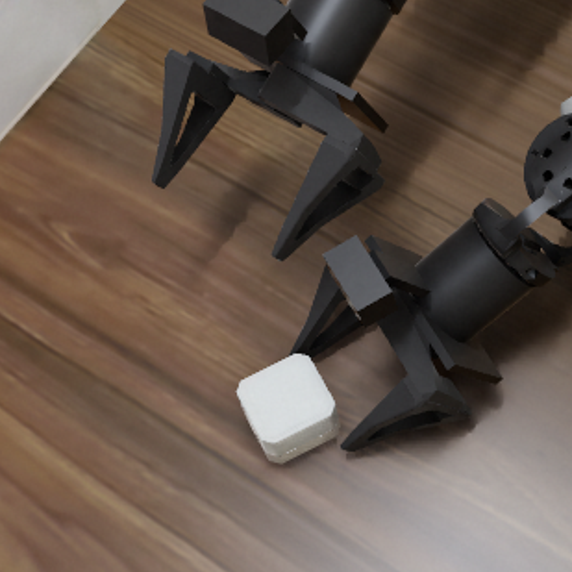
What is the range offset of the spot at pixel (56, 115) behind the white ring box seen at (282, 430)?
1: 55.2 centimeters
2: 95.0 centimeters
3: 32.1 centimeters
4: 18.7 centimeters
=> 4: 18.7 centimeters
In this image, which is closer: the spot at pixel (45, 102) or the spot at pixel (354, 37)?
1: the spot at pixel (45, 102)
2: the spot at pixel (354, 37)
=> 2: the spot at pixel (354, 37)
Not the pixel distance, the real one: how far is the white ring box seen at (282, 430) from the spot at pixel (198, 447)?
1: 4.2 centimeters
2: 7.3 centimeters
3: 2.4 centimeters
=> 2: 7.3 centimeters
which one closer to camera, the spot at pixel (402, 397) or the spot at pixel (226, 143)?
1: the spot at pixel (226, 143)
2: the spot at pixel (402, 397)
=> 2: the spot at pixel (402, 397)
